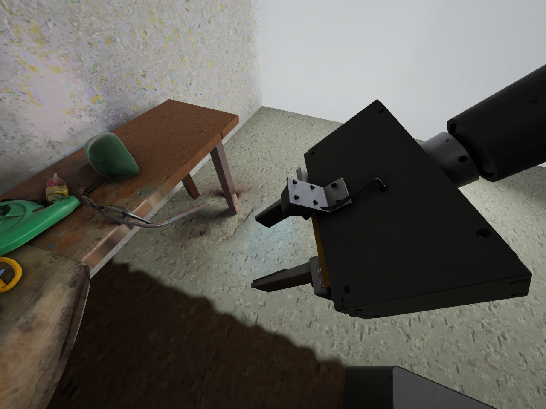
Query: In this picture, how far from the camera is the green blower cover at (15, 228)?
Result: 14.4 inches
Query: Could you figure out which of the glue bottle at (54, 196) and the yellow handled scissors at (7, 260) is farther away?
Result: the glue bottle
Query: Estimate the distance from the camera to the point at (189, 190).
Result: 40.1 inches
Query: How far does the green rounded casing at (101, 146) sit from the yellow handled scissors at (7, 260)?
Result: 11.1 inches
Query: In this picture, how far from the camera is the green rounded casing at (101, 146)?
Result: 18.7 inches
